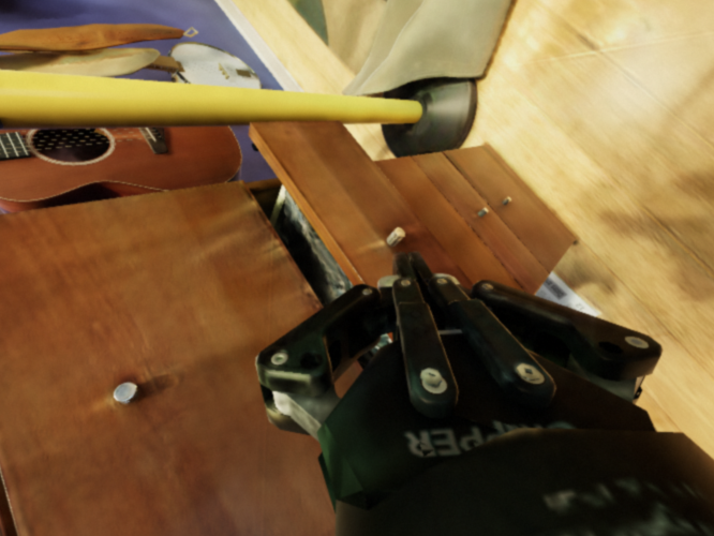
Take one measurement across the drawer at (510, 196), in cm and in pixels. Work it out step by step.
Physical size ≈ 34.7 cm
Edges: (467, 148), (563, 256)
Size in pixels = √((563 − 467)² + (256 − 148)²) = 144 px
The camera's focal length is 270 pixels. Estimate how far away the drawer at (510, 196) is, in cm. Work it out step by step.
Distance = focal length × physical size / size in pixels = 270 × 34.7 / 144 = 65.1 cm
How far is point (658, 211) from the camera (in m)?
0.608
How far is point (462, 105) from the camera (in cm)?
79.5
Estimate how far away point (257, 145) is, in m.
0.279
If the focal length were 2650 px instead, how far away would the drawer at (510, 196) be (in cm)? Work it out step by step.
Distance = focal length × physical size / size in pixels = 2650 × 34.7 / 144 = 638.6 cm
